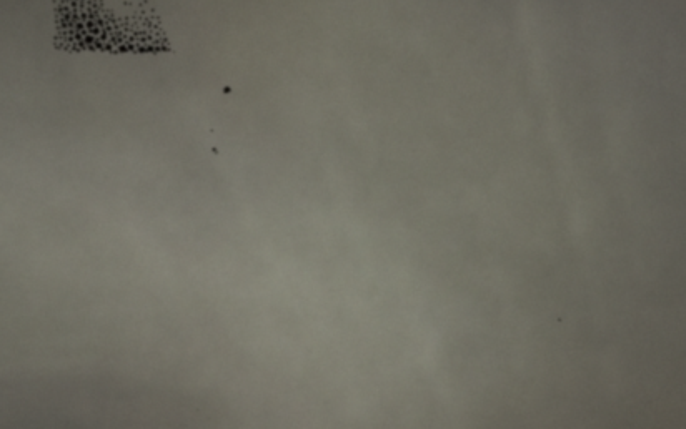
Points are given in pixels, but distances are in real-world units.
Euclidean the point at <82, 62>–the point at <330, 384> = 75mm
Euclidean the point at <470, 368>–the point at <104, 233> = 71mm
Euclidean the point at <245, 112>–the point at <169, 34> = 18mm
distance camera to the point at <330, 384> = 229mm
the point at <470, 368> depth value = 230mm
